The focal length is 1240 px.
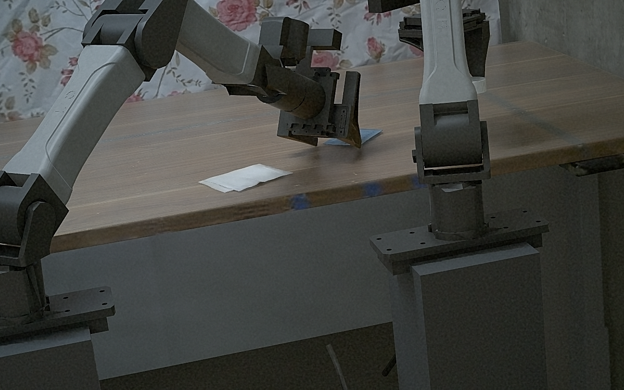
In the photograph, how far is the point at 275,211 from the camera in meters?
1.691

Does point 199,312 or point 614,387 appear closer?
point 614,387

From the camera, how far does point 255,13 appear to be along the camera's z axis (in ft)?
7.782

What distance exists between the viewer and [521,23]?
2.545 meters

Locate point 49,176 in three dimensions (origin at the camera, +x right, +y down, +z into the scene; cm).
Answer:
(-27.8, -1.9, 131.7)

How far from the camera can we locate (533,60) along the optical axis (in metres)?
2.313

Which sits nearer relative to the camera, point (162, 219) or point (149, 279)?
point (162, 219)

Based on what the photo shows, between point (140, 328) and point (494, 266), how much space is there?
1.990 meters

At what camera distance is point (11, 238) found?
1.298 metres

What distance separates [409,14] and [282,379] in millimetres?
1109

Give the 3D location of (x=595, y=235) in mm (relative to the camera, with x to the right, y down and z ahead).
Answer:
(511, 73, 2244)

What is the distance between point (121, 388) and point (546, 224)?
78.01 inches

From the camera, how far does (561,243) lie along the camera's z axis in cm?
251.8

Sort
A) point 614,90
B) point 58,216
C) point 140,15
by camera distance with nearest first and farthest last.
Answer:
point 58,216 → point 140,15 → point 614,90

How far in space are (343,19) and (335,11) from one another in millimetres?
23

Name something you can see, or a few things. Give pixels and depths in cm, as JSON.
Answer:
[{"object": "white tissue", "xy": [243, 175], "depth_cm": 178.7}]

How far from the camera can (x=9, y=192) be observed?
1307 millimetres

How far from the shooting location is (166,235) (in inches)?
125.50
